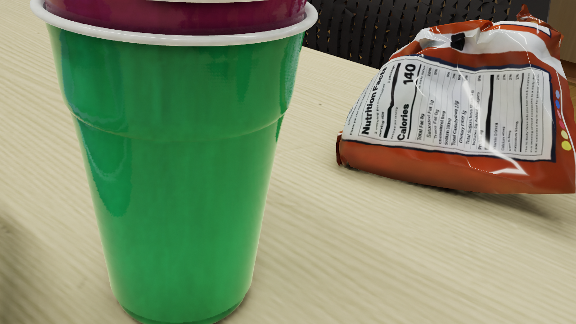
What distance is the red candy bag at (519,114) from the camera at? Report lengths in inches.
Around 12.4 in.
Need depth of the green cup at (165,248) from the camera. Report lengths in inches.
Around 7.8 in.
So how far away from us is pixel (362,9) in this picture? Report lengths in inches.
Around 30.5 in.
How far back from the lens is pixel (124,246)? Report lengths in inches.
Around 7.9 in.
Length of the straight line joining the green cup at (165,248) and pixel (367,291)? Report lengths in inches.
Around 3.8 in.
Please tell me the depth of pixel (446,119) as seen from the camera. Report lengths in inches.
Around 12.8 in.
